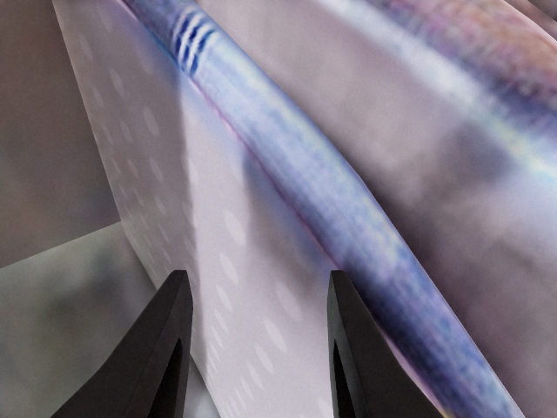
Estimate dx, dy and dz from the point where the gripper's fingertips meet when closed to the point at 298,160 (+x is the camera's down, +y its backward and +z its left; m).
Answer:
(-0.030, -0.004, -0.010)

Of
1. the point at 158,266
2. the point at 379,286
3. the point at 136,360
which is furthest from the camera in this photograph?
the point at 158,266

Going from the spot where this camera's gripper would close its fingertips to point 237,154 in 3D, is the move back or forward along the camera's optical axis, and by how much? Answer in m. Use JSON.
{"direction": "forward", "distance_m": 0.023}

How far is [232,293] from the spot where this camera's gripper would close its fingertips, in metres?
0.096

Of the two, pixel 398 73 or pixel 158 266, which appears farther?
pixel 158 266

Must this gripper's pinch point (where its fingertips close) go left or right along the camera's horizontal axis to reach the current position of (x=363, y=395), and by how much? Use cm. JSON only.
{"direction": "right", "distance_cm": 1.8}

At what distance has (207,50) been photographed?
13.2cm

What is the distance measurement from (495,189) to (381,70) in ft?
0.105

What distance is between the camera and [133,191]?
0.993 feet

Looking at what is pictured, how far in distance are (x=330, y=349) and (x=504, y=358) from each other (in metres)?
0.043

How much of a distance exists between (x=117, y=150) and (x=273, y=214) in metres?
0.173

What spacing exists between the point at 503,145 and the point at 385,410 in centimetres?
5.0

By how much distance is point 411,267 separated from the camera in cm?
10.7

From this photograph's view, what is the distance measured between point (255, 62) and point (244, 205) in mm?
44

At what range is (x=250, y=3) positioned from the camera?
0.381ft

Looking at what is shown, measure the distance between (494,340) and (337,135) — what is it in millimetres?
63

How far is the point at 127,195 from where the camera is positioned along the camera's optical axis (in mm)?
334

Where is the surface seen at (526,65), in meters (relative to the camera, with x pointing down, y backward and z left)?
(-0.023, -0.078, -0.041)

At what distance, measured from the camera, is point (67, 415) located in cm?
6.9

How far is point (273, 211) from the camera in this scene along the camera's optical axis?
13.3 cm

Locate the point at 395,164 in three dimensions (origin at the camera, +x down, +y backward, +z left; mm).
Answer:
(-10, -108, -27)

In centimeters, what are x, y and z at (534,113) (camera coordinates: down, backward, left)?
(-1.6, -7.8, -4.2)

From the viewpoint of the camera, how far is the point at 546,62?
77mm

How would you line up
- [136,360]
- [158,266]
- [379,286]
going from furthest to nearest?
[158,266] → [379,286] → [136,360]

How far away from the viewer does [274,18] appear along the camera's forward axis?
11.2 cm

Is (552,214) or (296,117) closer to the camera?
(552,214)

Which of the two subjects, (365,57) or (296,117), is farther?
(296,117)
